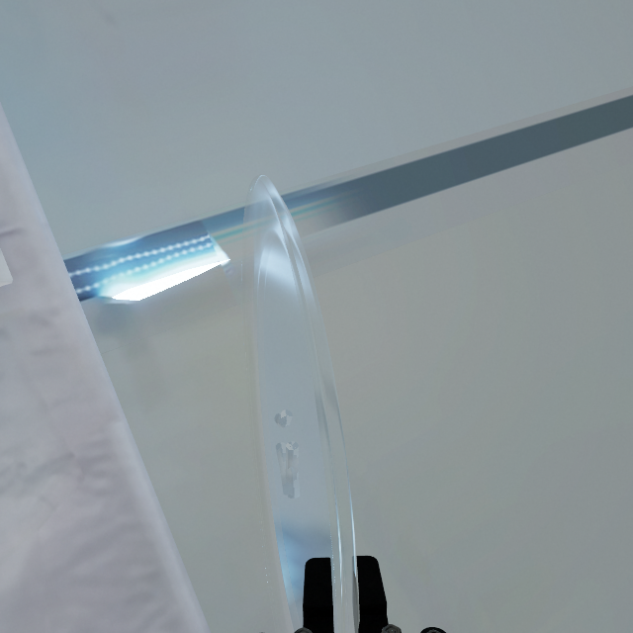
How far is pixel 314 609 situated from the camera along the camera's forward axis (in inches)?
5.96

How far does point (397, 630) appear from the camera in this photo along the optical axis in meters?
0.14

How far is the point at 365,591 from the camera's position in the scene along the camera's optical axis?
156mm

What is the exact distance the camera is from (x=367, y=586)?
158 millimetres

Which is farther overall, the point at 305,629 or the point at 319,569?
the point at 319,569

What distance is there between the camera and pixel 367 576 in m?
0.16

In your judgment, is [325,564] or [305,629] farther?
[325,564]

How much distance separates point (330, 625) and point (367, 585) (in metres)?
0.01

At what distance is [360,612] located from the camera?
15.2 cm

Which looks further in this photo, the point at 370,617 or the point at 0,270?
the point at 0,270

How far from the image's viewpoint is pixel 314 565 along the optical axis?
0.17 meters

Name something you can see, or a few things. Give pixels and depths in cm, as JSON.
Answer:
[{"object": "glass turntable", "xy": [316, 480], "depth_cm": 18.9}]

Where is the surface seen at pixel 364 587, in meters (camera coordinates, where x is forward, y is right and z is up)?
(0.158, 0.013, -0.075)

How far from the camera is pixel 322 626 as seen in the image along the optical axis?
14.9cm

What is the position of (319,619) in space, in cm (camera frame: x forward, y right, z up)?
(15.1, 0.1, -8.0)

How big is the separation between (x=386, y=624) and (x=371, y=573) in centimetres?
1.6
